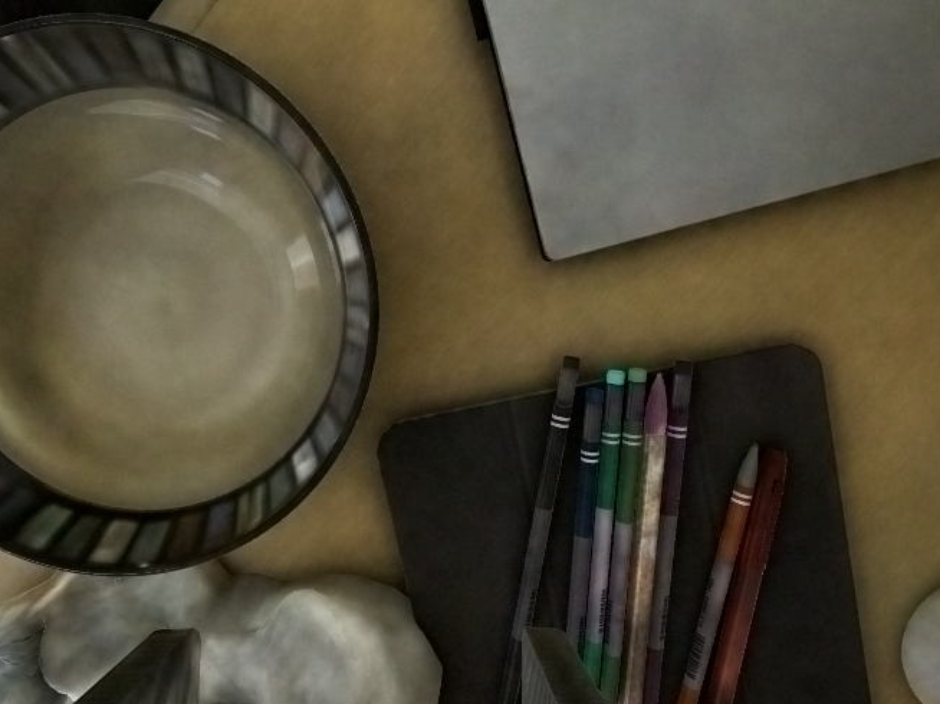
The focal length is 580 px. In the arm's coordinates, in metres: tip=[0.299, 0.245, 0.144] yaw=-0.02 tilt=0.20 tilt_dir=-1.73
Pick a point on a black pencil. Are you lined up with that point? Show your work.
Black pencil: pixel (515, 660)
Where the gripper would land: (412, 434)
Offset right in the image ≈ 0.046 m
Offset up in the image ≈ -0.100 m
Image right, in the arm's axes = (cos(yaw), sin(yaw)) = (cos(-0.02), sin(-0.02)) = (1.000, -0.020)
Image up, in the arm's axes = (-sin(yaw), cos(yaw)) = (0.020, 1.000)
Move = offset right × image right + offset up × image up = 0.046 × (1.000, -0.020) + (-0.100) × (0.020, 1.000) = (0.044, -0.101) m
Target = tip + move = (0.299, 0.245) + (0.044, -0.101) = (0.343, 0.144) m
Distance to move = √(0.044² + (-0.101)²) = 0.110 m
Lined up (within 0.02 m)? 0.110 ≥ 0.02, so no
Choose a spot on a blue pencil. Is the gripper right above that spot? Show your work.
Blue pencil: pixel (584, 529)
Where the gripper would land: (412, 434)
Offset right in the image ≈ 0.075 m
Offset up in the image ≈ -0.040 m
Image right, in the arm's axes = (cos(yaw), sin(yaw)) = (cos(-0.02), sin(-0.02)) = (1.000, -0.020)
Image up, in the arm's axes = (-sin(yaw), cos(yaw)) = (0.020, 1.000)
Move = offset right × image right + offset up × image up = 0.075 × (1.000, -0.020) + (-0.040) × (0.020, 1.000) = (0.074, -0.042) m
Target = tip + move = (0.299, 0.245) + (0.074, -0.042) = (0.373, 0.203) m
Distance to move = √(0.074² + (-0.042)²) = 0.085 m
Lined up (within 0.02 m)? 0.085 ≥ 0.02, so no
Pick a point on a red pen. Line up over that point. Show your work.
Red pen: pixel (752, 535)
Where the gripper would land: (412, 434)
Offset right in the image ≈ 0.145 m
Offset up in the image ≈ -0.041 m
Image right, in the arm's axes = (cos(yaw), sin(yaw)) = (cos(-0.02), sin(-0.02)) = (1.000, -0.020)
Image up, in the arm's axes = (-sin(yaw), cos(yaw)) = (0.020, 1.000)
Move = offset right × image right + offset up × image up = 0.145 × (1.000, -0.020) + (-0.041) × (0.020, 1.000) = (0.144, -0.044) m
Target = tip + move = (0.299, 0.245) + (0.144, -0.044) = (0.443, 0.201) m
Distance to move = √(0.144² + (-0.044)²) = 0.151 m
Lined up before moving (within 0.02 m)? 0.151 ≥ 0.02, so no
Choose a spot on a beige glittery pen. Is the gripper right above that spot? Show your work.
Beige glittery pen: pixel (636, 602)
Where the gripper would land: (412, 434)
Offset right in the image ≈ 0.097 m
Offset up in the image ≈ -0.071 m
Image right, in the arm's axes = (cos(yaw), sin(yaw)) = (cos(-0.02), sin(-0.02)) = (1.000, -0.020)
Image up, in the arm's axes = (-sin(yaw), cos(yaw)) = (0.020, 1.000)
Move = offset right × image right + offset up × image up = 0.097 × (1.000, -0.020) + (-0.071) × (0.020, 1.000) = (0.096, -0.073) m
Target = tip + move = (0.299, 0.245) + (0.096, -0.073) = (0.395, 0.172) m
Distance to move = √(0.096² + (-0.073)²) = 0.121 m
Lined up (within 0.02 m)? 0.121 ≥ 0.02, so no
